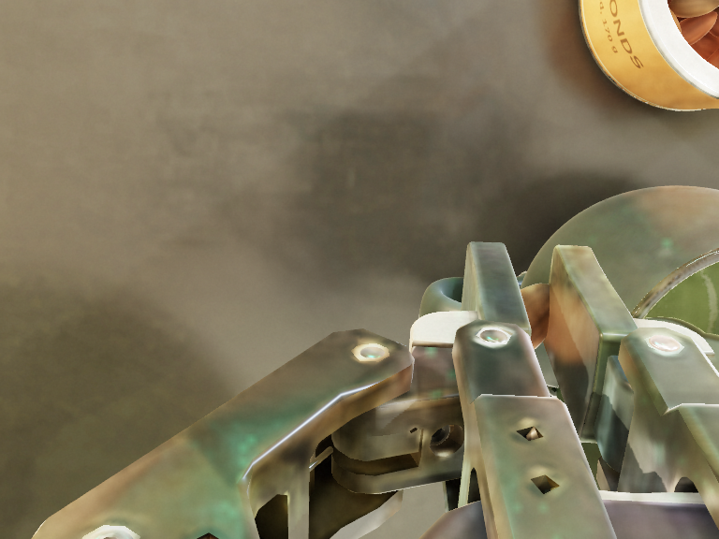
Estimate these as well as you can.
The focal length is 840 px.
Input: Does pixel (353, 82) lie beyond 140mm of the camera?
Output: yep
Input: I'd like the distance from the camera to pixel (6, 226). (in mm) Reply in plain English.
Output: The depth is 314mm.
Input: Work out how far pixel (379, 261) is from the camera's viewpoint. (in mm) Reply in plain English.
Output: Close to 321mm.
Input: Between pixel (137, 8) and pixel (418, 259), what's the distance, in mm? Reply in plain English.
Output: It's about 138mm.
